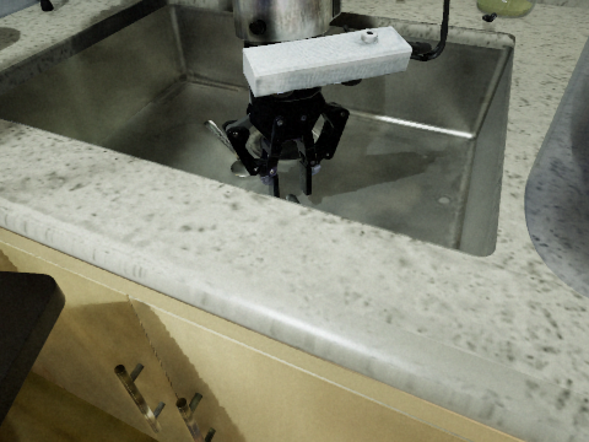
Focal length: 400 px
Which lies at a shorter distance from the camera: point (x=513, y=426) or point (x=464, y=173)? Of point (x=513, y=426) and point (x=464, y=173), the lower depth value goes to point (x=513, y=426).
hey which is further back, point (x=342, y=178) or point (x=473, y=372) Between point (x=342, y=178) and point (x=473, y=372), the greater distance from the camera belongs to point (x=342, y=178).
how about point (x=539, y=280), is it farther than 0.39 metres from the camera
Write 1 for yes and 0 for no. 0
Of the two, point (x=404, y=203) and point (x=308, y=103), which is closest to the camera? Out of point (x=404, y=203) and point (x=308, y=103), closest to the camera is point (x=308, y=103).
